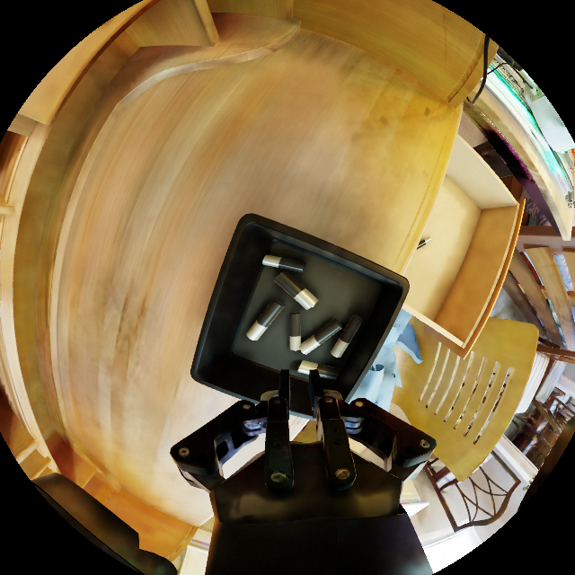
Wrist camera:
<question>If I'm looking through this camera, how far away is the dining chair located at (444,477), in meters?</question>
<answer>~0.775 m</answer>
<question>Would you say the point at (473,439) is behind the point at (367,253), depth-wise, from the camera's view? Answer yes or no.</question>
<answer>yes</answer>
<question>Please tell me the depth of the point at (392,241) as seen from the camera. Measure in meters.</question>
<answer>~0.226 m</answer>
